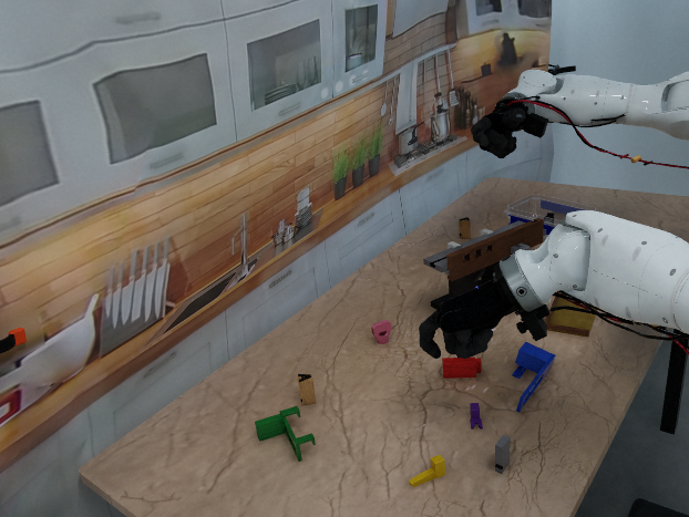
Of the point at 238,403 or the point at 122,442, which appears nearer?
the point at 122,442

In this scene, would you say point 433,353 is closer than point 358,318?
Yes

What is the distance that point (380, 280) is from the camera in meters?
1.554

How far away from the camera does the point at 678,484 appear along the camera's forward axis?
73.93 inches

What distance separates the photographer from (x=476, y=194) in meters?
2.016

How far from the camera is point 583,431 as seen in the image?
1.028m

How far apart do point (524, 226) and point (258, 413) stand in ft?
2.094

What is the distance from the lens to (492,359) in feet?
4.013

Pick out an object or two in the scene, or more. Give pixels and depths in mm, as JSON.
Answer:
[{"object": "green bracket", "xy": [279, 427], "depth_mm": 1073}, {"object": "blue angled toy", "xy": [541, 357], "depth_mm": 1155}, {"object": "rail", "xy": [523, 235], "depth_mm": 1321}]

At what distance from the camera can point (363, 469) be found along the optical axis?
99.1 centimetres

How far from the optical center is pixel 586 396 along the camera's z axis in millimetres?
1102

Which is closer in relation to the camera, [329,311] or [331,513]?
[331,513]

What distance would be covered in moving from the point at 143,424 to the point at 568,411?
725 millimetres

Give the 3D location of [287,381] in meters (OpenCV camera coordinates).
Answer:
(-0.109, 0.232, 1.216)

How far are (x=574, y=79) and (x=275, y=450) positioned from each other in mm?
978

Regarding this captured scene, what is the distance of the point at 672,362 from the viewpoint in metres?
1.966

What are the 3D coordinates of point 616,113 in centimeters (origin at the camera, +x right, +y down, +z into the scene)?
(55.4, -29.6, 136.1)

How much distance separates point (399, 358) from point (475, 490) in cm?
35.7
